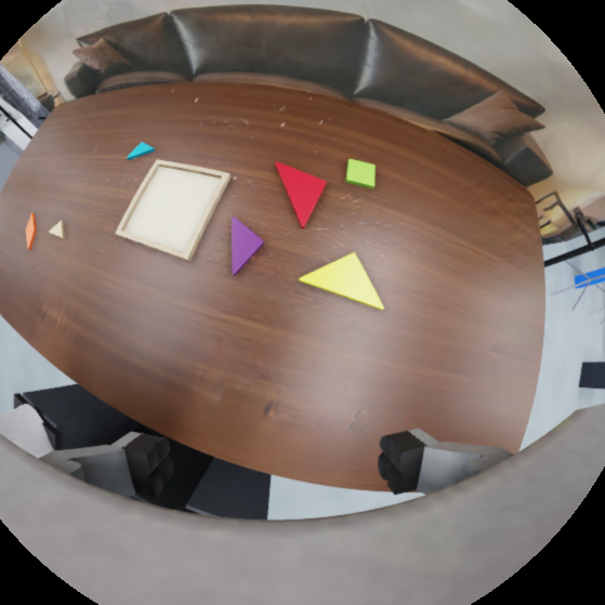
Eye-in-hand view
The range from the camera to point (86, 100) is 15 inches.
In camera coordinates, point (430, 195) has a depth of 16 inches.
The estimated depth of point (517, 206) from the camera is 17 inches.
